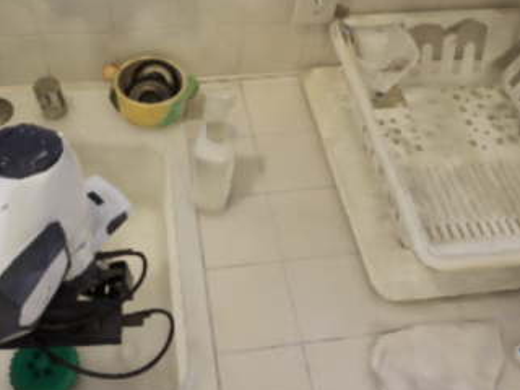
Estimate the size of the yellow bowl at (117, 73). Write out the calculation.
Physical span ≈ 14.3 cm
Edges: (111, 63), (181, 113)
Span in the image = √((181 − 111)² + (113 − 63)²) = 86 px
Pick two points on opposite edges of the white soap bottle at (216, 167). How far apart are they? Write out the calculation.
Physical span ≈ 5.3 cm
Edges: (193, 164), (232, 170)
Span in the image = √((232 − 193)² + (170 − 164)²) = 39 px
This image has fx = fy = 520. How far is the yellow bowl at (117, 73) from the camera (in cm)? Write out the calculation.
Depth = focal length × physical span ÷ span in the image = 520 × 14.3 ÷ 86 = 86.5 cm
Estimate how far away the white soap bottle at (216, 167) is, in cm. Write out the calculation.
Depth = focal length × physical span ÷ span in the image = 520 × 5.3 ÷ 39 = 70.7 cm
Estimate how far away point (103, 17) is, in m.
0.812
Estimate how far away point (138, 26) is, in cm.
83.6
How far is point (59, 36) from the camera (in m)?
0.831
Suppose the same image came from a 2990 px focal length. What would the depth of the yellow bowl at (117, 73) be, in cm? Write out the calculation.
Depth = focal length × physical span ÷ span in the image = 2990 × 14.3 ÷ 86 = 497.2 cm
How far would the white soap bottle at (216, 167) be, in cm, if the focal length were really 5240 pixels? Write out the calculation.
Depth = focal length × physical span ÷ span in the image = 5240 × 5.3 ÷ 39 = 712.1 cm
